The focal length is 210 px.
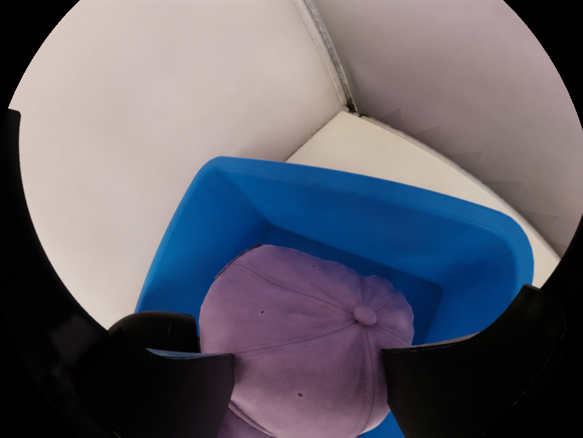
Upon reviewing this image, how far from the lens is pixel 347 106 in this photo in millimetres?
377

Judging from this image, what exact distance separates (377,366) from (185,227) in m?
0.219

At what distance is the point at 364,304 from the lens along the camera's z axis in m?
0.116

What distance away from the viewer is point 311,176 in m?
0.144

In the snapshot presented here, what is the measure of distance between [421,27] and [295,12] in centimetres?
19.1

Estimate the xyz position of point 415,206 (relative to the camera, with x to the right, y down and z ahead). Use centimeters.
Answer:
(7.0, -0.7, 10.4)

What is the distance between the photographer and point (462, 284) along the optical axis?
5.00 inches

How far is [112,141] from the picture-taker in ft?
0.634

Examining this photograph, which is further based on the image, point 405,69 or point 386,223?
point 405,69

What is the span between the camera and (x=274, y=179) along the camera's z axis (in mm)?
167

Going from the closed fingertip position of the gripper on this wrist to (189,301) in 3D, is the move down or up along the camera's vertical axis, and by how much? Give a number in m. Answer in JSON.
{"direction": "down", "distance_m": 0.042}

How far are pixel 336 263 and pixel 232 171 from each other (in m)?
0.131

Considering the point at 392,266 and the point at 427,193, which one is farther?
the point at 392,266

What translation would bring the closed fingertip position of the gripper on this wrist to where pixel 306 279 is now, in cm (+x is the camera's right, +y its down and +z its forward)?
(0.1, -2.2, 5.6)

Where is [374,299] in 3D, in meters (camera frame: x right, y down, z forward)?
(0.055, 0.054, 0.126)

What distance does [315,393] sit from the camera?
0.206 feet

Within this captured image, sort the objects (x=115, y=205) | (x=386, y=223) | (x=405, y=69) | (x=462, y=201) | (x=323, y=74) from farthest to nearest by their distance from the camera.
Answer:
(x=323, y=74), (x=115, y=205), (x=405, y=69), (x=386, y=223), (x=462, y=201)

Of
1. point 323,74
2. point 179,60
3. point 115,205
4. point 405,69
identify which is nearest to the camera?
point 179,60

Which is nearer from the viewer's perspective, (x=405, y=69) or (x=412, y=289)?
(x=412, y=289)

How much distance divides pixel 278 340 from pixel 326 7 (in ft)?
1.286

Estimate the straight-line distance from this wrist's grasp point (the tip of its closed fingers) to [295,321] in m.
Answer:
0.021

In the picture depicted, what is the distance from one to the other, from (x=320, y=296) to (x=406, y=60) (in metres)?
0.299

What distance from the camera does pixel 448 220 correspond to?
0.310 ft

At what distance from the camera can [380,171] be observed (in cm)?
26.3

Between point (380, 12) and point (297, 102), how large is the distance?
0.689 feet

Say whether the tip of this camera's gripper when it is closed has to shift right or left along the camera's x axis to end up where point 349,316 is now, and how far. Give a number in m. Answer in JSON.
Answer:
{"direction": "right", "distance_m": 0.023}

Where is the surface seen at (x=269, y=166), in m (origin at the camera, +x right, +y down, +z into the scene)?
(-0.018, -0.043, 0.168)
